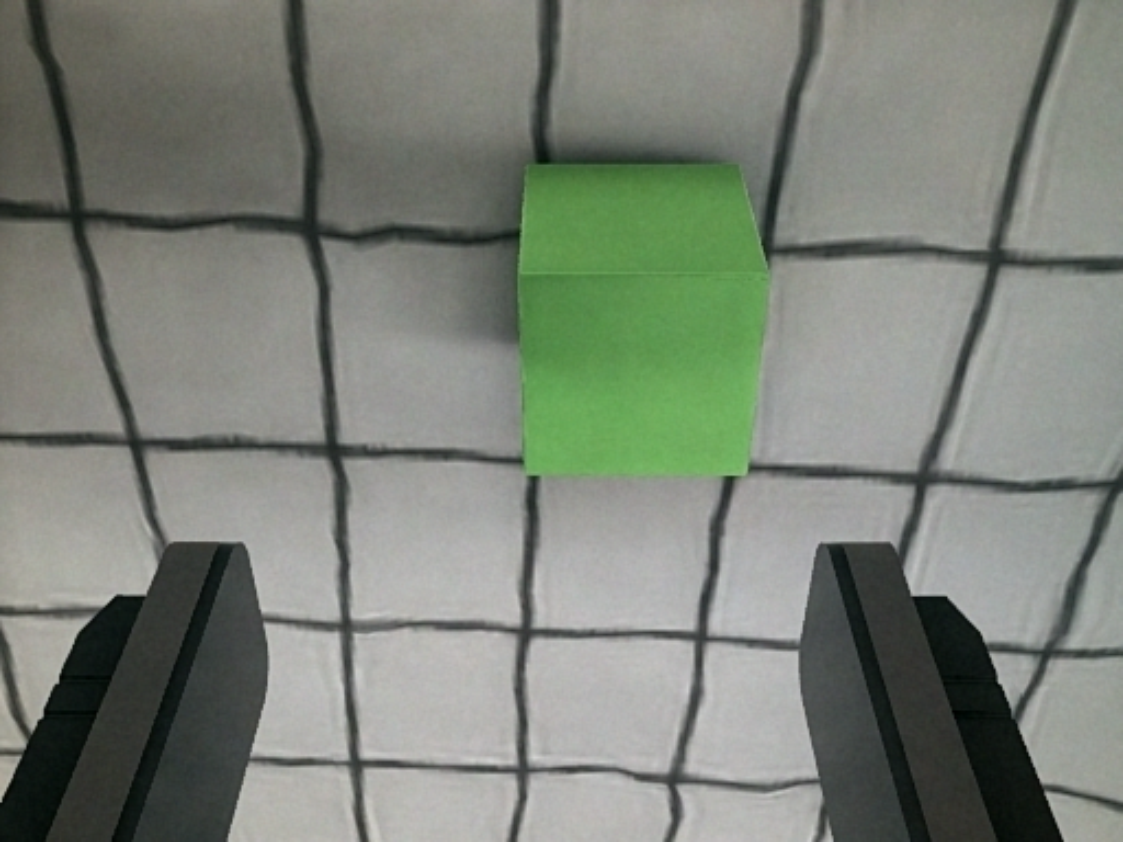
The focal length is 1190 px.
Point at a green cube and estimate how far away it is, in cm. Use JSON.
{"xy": [630, 376], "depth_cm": 17.2}
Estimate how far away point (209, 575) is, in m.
0.11
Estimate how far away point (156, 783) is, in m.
0.10
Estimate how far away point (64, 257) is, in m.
0.20
